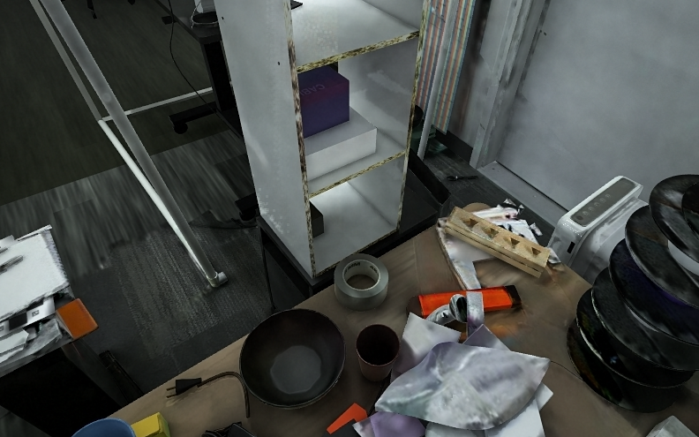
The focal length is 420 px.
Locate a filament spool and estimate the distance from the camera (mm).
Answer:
(630, 327), 645 mm

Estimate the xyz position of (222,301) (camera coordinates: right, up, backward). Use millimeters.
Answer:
(-486, -321, -1686)

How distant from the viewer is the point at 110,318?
164.4 cm

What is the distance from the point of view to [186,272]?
178.4 centimetres

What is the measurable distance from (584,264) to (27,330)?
1.526m

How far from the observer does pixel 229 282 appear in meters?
1.748

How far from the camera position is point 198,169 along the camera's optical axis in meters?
2.232

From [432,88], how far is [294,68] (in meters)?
1.187

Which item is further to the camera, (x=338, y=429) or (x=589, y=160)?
(x=589, y=160)

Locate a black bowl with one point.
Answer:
(313, 363)

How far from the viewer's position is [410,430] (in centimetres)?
63.5

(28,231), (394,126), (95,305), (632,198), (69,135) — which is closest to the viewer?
(394,126)

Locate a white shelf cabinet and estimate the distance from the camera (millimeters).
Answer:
(277,35), 702 millimeters

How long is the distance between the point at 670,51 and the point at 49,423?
84.93 inches

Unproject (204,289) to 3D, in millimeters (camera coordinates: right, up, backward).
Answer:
(-569, -279, -1727)

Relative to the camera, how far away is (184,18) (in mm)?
1360

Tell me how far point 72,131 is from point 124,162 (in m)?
0.453

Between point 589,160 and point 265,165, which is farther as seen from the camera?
point 589,160

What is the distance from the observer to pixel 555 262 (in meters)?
0.903

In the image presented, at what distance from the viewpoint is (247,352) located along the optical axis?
0.730 metres
